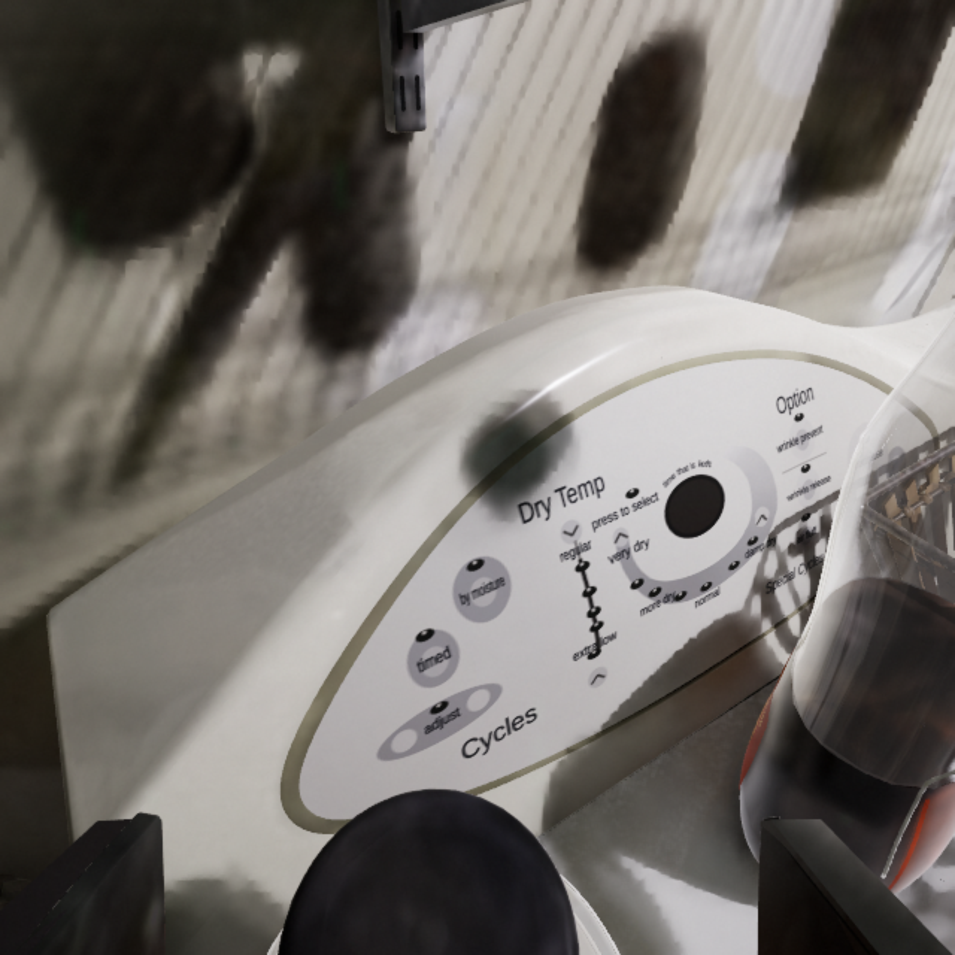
[request] Which side of the fingers is the spot at pixel x=890, y=815 on, and how far over?
[reply] Right by 12.3 cm.
[request] Which side of the fingers is the spot at pixel x=70, y=364 on, and how far over?
[reply] Left by 23.9 cm.
[request] Which side of the fingers is the spot at pixel x=682, y=654 on, and how far over?
[reply] Right by 8.9 cm.
[request] Would the spot at pixel x=682, y=654 remain out ahead of the end effector after it moves 40 cm forward? Yes or no?
[reply] No.
[request] How far forward, along the gripper's axis, is the spot at pixel x=890, y=815 from the tips of the jaws?
[reply] 10.7 cm.
[request] What is the depth gap between the gripper fingertips and the spot at pixel x=70, y=364, along the approach direction only?
[reply] 29.7 cm.
[request] What's the end-effector-frame vertical offset between the gripper's line and the spot at pixel x=70, y=364?
[reply] Up by 10.7 cm.
